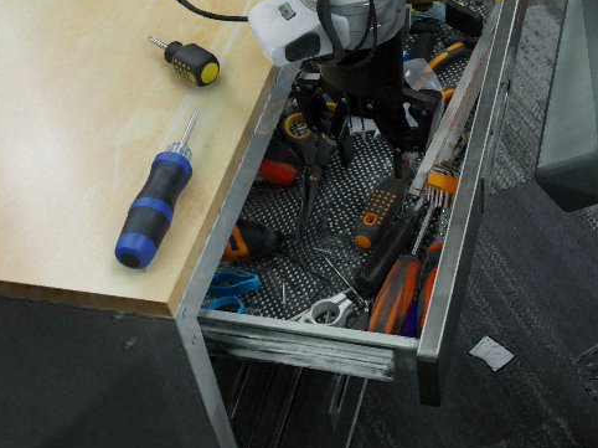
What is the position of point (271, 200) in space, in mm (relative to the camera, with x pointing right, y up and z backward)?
(-29, 24, -1136)

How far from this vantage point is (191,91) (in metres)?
1.08

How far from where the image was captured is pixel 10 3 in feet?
4.04

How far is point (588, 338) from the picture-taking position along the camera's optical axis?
6.149 ft

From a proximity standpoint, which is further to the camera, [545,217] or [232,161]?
[545,217]

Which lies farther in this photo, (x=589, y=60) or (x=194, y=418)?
(x=194, y=418)

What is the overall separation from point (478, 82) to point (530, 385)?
782 mm

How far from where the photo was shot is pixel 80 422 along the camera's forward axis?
42.81 inches

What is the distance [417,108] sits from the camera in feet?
3.18

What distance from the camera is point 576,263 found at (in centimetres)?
198.7

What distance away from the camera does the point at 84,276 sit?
92.9 cm

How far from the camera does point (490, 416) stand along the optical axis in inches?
70.73

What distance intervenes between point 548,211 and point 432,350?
1.23 m

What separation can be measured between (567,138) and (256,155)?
0.59 m

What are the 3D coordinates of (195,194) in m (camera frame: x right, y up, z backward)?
(-0.092, 0.026, -0.979)

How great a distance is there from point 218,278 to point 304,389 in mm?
292

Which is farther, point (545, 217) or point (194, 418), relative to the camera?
point (545, 217)
